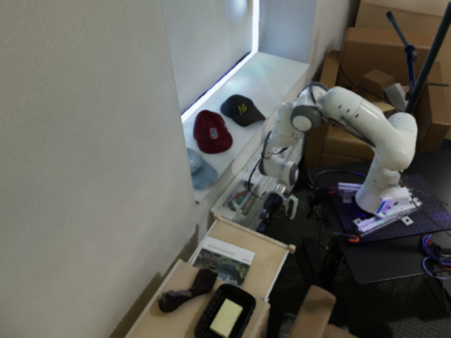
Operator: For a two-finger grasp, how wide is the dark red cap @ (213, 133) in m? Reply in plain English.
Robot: The dark red cap @ (213, 133) is roughly 0.18 metres across.
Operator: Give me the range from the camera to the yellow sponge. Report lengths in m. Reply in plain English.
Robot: The z-distance from the camera to the yellow sponge is 1.21 metres.
